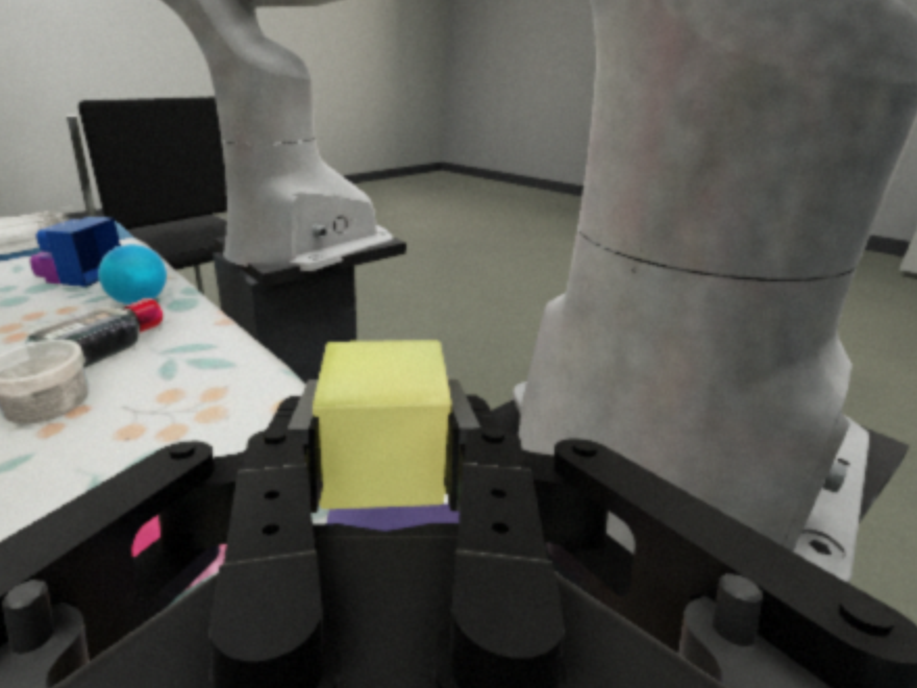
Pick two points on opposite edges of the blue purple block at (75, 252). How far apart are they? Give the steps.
Physical span ≈ 7.6 cm
Edges: (75, 219), (75, 285)
Span in pixels = 285 - 219 = 66 px
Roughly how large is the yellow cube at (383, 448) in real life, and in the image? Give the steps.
Physical span ≈ 4.6 cm
Edges: (380, 342), (385, 506)
Span in pixels = √((385 - 380)² + (506 - 342)²) = 164 px
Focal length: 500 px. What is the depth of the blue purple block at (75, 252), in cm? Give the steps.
Distance = focal length · physical span / span in pixels = 500 · 7.6 / 66 = 57.6 cm
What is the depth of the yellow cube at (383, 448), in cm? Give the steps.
Distance = focal length · physical span / span in pixels = 500 · 4.6 / 164 = 14.0 cm
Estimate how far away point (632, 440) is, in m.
0.226
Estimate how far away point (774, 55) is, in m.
0.159
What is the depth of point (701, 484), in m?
0.218
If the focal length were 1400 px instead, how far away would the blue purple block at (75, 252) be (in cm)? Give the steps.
Distance = focal length · physical span / span in pixels = 1400 · 7.6 / 66 = 161.2 cm
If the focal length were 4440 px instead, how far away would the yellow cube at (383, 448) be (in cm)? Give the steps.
Distance = focal length · physical span / span in pixels = 4440 · 4.6 / 164 = 124.5 cm
